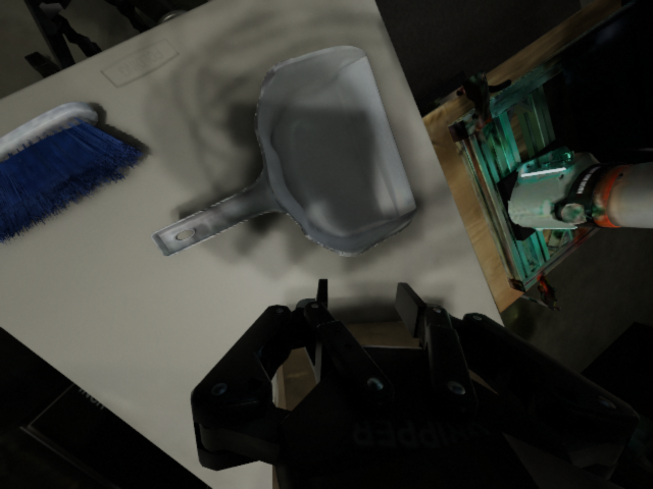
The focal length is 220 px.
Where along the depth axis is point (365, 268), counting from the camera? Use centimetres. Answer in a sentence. Point (365, 268) sits about 35.6 cm away.
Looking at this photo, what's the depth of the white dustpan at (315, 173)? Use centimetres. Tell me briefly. Close to 30.7 cm.
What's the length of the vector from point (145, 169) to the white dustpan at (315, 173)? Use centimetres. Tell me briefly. Close to 20.8 cm.
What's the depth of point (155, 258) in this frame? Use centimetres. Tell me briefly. Around 27.6 cm.
